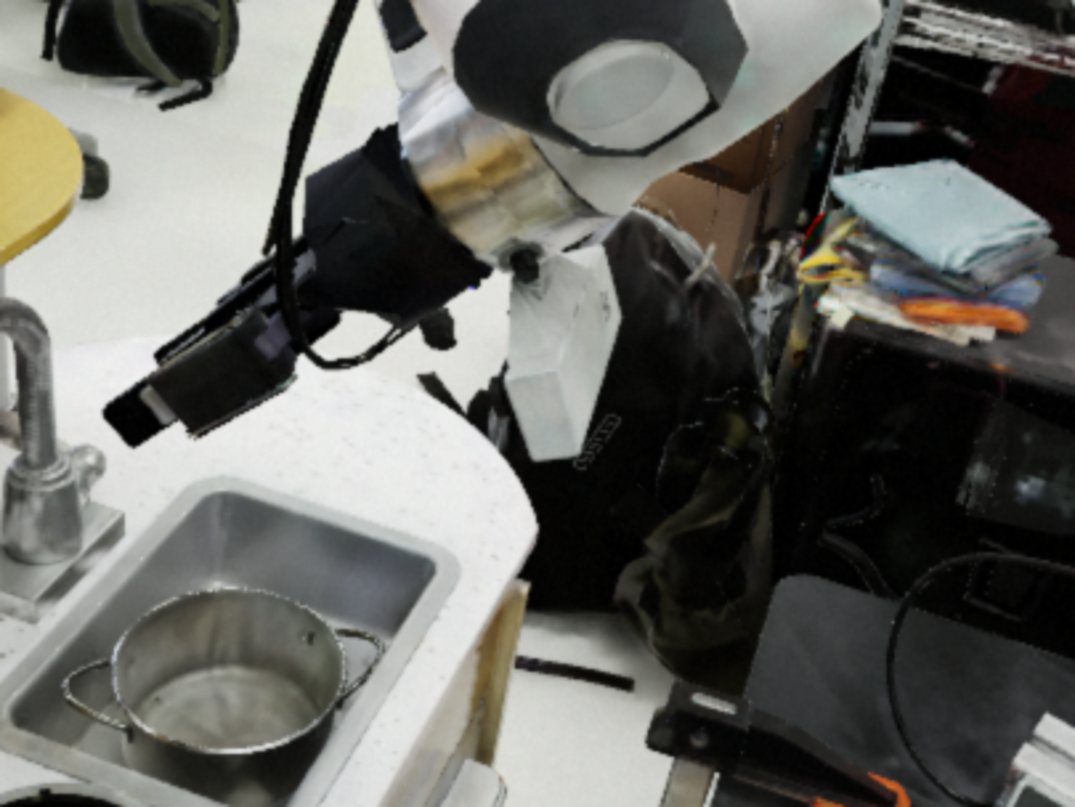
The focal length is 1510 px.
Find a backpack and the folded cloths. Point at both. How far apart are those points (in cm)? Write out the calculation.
Backpack: pixel (725, 585), depth: about 164.4 cm
Folded cloths: pixel (935, 280), depth: about 157.4 cm
Difference in the image plane: about 39.2 cm
Depth difference = 164.4 - 157.4 = 7.0 cm
Distance = sqrt(difference in the image plane^2 + depth difference^2) = sqrt(39.2^2 + 7.0^2) = 39.8 cm
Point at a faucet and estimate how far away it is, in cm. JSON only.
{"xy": [33, 349], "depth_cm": 80.1}
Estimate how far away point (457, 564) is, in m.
0.942
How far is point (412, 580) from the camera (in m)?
0.953
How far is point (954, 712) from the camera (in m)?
0.701
